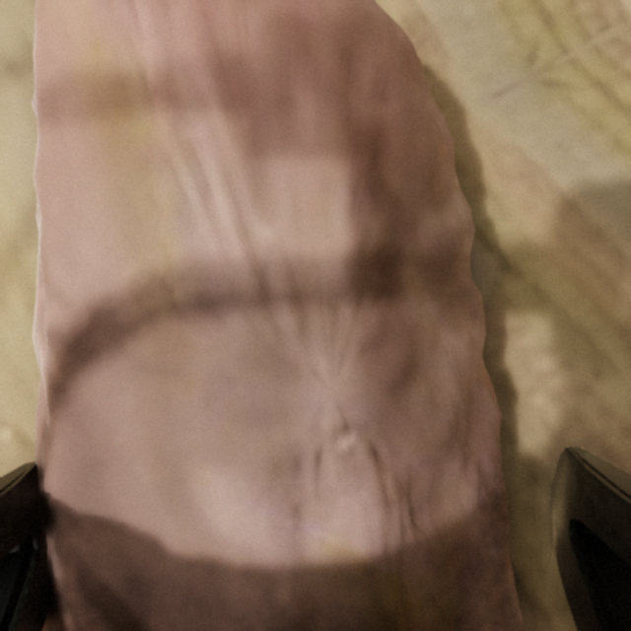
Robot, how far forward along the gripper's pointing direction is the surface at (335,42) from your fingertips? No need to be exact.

1cm.

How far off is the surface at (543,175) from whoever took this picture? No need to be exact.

The depth is 13cm.

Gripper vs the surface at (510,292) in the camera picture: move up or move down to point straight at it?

Head up to aim at the surface at (510,292).

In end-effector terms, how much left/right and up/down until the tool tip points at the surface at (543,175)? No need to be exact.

6cm to the right and 4cm up, then it's aligned.

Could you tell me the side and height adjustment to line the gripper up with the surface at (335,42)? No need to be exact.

Shift 1cm to the right and 7cm up.

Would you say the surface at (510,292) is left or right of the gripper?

Hmm, right.

